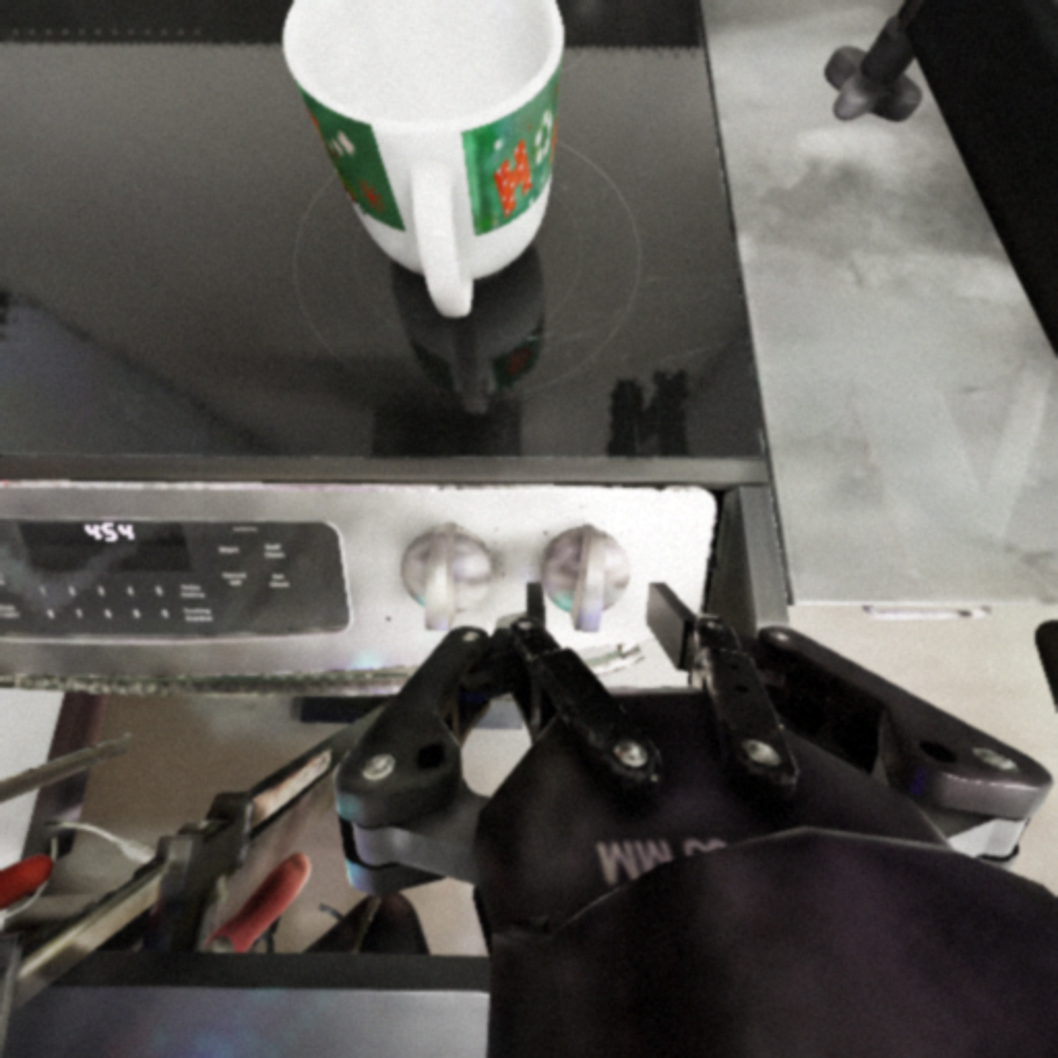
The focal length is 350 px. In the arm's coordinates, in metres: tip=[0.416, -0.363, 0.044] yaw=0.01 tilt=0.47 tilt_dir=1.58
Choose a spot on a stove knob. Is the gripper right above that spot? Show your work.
Stove knob: at (447, 583)
Where the gripper would land: (589, 599)
Offset right in the picture ≈ -0.072 m
Offset up in the picture ≈ 0.008 m
Picture right, in the arm's axes = (cos(yaw), sin(yaw)) = (cos(0.01), sin(0.01)) = (1.000, 0.010)
Picture up, in the arm's axes = (-sin(yaw), cos(yaw)) = (-0.010, 1.000)
Move = offset right · picture right + offset up · picture up = -0.072 · (1.000, 0.010) + 0.008 · (-0.010, 1.000) = (-0.072, 0.007) m
New position = tip + move = (0.416, -0.363) + (-0.072, 0.007) = (0.344, -0.356) m
Length of the move = √((-0.072)² + 0.007²) = 0.072 m
Lined up (within 0.02 m)? 0.072 ≥ 0.02, so no
